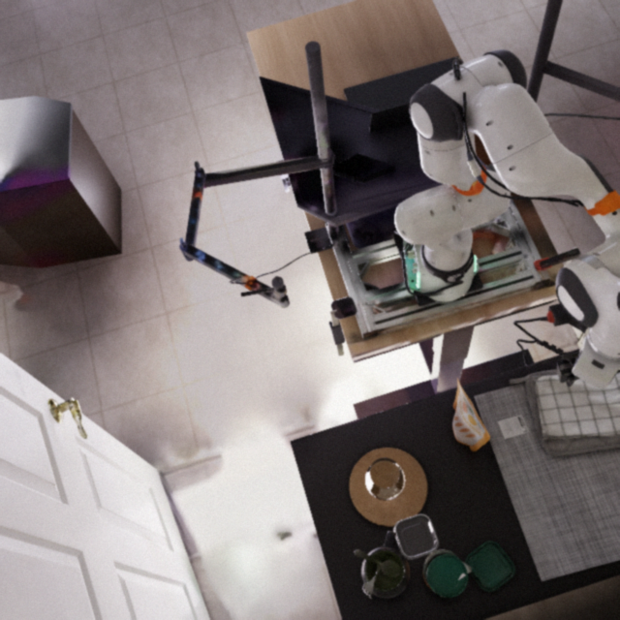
The scene depth at the surface at (448,541) is 165 cm.
The scene depth at the clear drinking glass at (380,476) is 171 cm.
The scene depth at the clear container at (423,541) is 166 cm.
The scene depth at the grey placemat at (582,525) is 163 cm.
